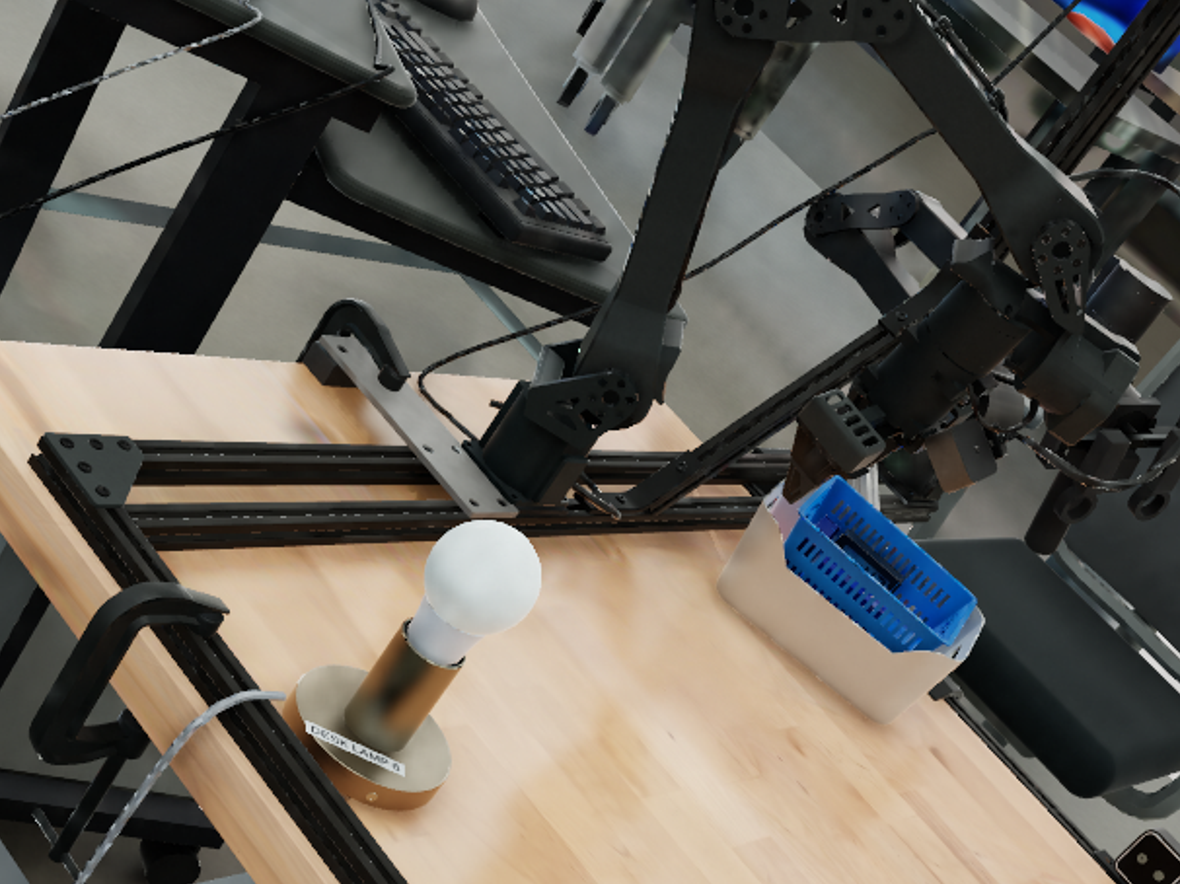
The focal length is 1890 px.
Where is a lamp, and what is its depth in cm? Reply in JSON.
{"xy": [333, 715], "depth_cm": 101.7}
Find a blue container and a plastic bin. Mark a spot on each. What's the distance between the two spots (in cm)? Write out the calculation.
Blue container: at (836, 489), depth ≈ 150.6 cm
Plastic bin: at (779, 616), depth ≈ 143.3 cm
Gap across the image ≈ 11.5 cm
Depth gap = 150.6 - 143.3 = 7.3 cm
Distance = sqrt(gap across the image^2 + depth gap^2) = sqrt(11.5^2 + 7.3^2) = 13.6 cm
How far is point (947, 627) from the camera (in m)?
1.46
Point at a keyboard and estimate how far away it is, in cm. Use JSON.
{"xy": [561, 222], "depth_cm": 166.9}
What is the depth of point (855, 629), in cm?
141.3
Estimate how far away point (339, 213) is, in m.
1.58
